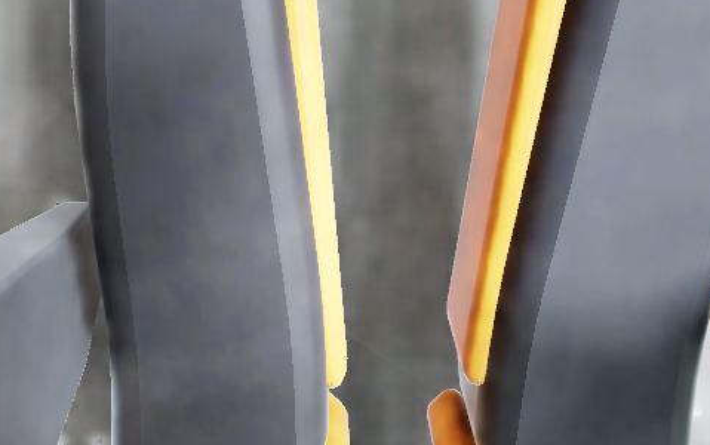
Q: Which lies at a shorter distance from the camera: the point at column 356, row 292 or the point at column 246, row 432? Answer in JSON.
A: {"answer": "point at column 246, row 432"}
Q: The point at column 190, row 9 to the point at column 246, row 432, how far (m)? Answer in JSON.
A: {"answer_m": 0.053}
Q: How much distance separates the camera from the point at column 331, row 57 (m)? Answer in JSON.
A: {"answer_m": 0.125}
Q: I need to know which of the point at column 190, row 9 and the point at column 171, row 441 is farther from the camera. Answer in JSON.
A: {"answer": "point at column 171, row 441"}
